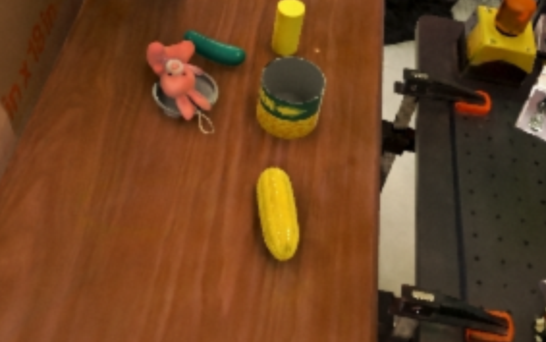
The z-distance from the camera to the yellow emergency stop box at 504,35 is 80.3 centimetres.
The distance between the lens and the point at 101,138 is 72.1 centimetres.
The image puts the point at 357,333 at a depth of 62.6 centimetres.
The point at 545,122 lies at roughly 78.3 centimetres from the camera.
